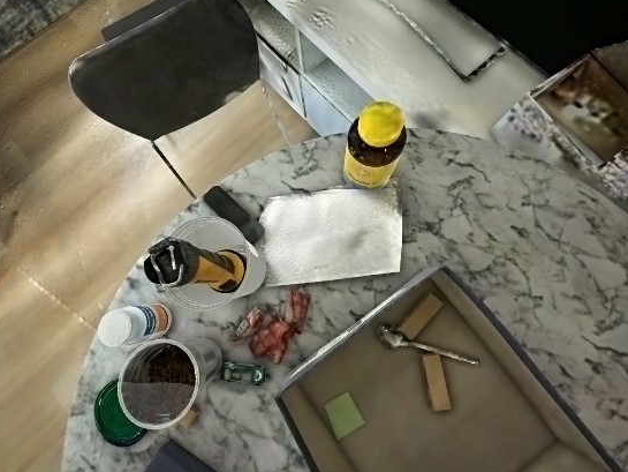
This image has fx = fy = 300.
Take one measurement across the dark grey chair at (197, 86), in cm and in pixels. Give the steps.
Physical size: about 40.9 cm
Endpoints: (122, 129), (259, 51)
Size in pixels = sqrt((259 - 122)^2 + (129 - 51)^2) = 158 px
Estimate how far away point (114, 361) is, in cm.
48.7
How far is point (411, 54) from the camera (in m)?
0.72
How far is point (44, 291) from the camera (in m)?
1.28
